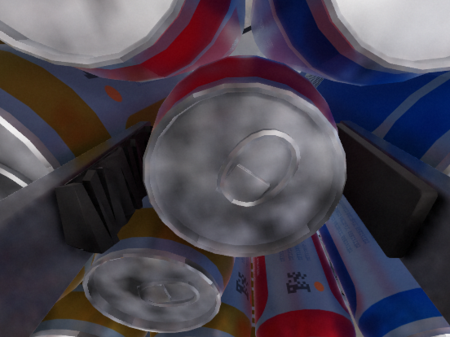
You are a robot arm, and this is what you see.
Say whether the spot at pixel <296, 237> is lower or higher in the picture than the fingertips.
In the picture, the spot at pixel <296, 237> appears lower than the fingertips.

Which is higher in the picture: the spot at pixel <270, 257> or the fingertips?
In the picture, the fingertips appear higher than the spot at pixel <270, 257>.

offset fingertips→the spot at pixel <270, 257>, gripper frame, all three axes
The fingertips will meet the spot at pixel <270, 257> after a gripper-frame move of 2.1 cm to the right, 10.3 cm down and 2.8 cm forward.

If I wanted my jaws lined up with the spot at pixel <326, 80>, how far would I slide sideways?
The lateral offset of the spot at pixel <326, 80> from the gripper fingertips is 4.8 cm to the right.

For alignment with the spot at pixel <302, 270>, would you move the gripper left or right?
The side of the gripper that the spot at pixel <302, 270> is on is the right.

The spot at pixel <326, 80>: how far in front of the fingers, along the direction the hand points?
Only counting the approach direction, the spot at pixel <326, 80> is forward of the fingertip plane by 5.6 cm.

